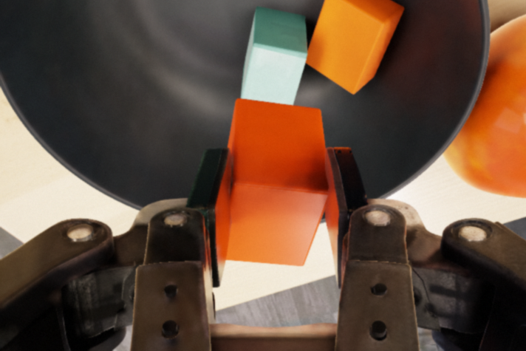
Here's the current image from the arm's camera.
To center the gripper on the orange block near x=337, y=31, go left or right?
Answer: Confirmed: right.
I need the approach-axis distance from the fingertips to the orange block near x=337, y=31.
Answer: Looks like 84 mm.
How far am I from the block near x=278, y=60, measured at the fingertips?
Answer: Around 77 mm, I'd say.
Which direction along the image's vertical axis must the gripper shift to point at the orange block near x=337, y=31?
Answer: Up, in its own frame.
